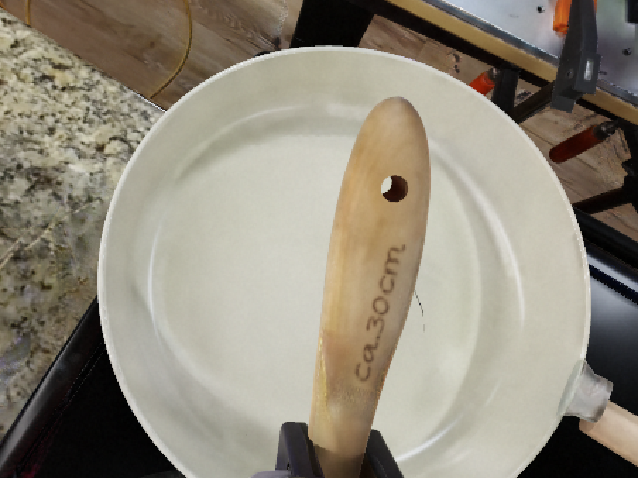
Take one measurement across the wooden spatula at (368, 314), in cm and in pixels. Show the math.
Physical size ≈ 2.1 cm
Edge pixels: (321, 306), (404, 321)
Size in the image = √((404 − 321)² + (321 − 306)²) = 84 px
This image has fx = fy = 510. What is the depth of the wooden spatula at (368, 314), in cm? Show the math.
Depth = focal length × physical size / size in the image = 510 × 2.1 / 84 = 12.8 cm
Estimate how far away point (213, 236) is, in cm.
34.6
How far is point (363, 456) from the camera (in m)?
0.14
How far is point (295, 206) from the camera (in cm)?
35.4
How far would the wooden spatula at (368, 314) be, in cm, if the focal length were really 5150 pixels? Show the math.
Depth = focal length × physical size / size in the image = 5150 × 2.1 / 84 = 128.8 cm
